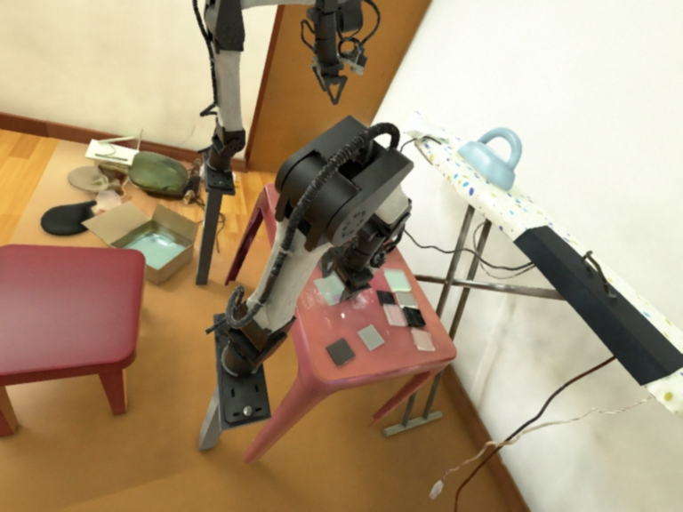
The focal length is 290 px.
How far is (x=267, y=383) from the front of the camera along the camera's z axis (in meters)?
1.081

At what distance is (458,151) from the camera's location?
1002mm

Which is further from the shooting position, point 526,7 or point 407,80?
point 407,80

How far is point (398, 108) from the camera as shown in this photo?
1831 millimetres

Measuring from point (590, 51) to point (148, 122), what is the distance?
1.958 metres

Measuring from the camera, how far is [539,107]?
3.683 feet

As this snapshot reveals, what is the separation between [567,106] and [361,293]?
101.9cm

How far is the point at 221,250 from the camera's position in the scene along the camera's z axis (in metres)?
1.415

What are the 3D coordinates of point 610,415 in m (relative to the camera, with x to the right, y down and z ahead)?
(0.840, 0.498, 0.910)

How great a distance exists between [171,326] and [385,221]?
3.181 feet

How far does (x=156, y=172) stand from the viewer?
145.2 cm

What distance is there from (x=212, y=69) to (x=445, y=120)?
1204mm

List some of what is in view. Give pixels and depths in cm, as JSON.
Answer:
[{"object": "ironing board", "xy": [576, 276], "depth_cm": 66.7}, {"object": "green bag", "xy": [160, 172], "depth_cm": 146.6}, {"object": "clothes iron", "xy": [492, 164], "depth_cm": 90.9}, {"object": "greenish tile", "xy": [330, 293], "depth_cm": 68.1}, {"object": "cardboard box", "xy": [116, 228], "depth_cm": 114.2}]

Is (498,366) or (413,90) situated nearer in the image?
(498,366)

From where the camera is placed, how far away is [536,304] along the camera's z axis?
1104 mm

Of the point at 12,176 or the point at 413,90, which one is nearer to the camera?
the point at 12,176

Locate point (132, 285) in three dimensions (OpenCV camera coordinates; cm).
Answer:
(-57.5, 8.2, 80.3)

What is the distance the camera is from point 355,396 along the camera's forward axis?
1.186 m
